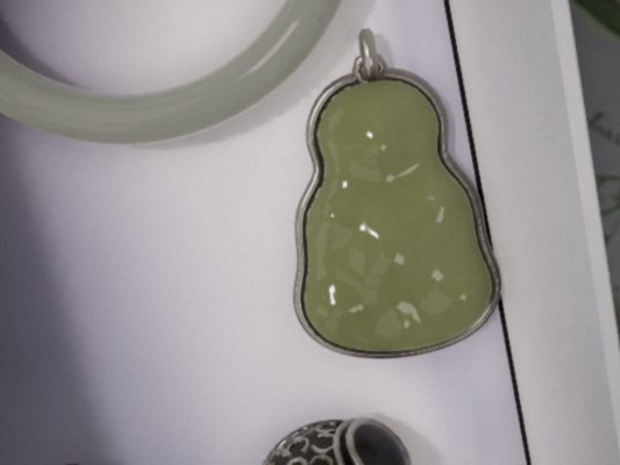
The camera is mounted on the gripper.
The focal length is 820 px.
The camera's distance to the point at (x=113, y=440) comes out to 0.134 meters.
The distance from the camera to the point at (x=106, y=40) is 0.121 meters.
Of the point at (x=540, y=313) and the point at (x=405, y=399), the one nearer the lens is the point at (x=540, y=313).
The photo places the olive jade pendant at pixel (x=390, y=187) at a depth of 0.120 meters.
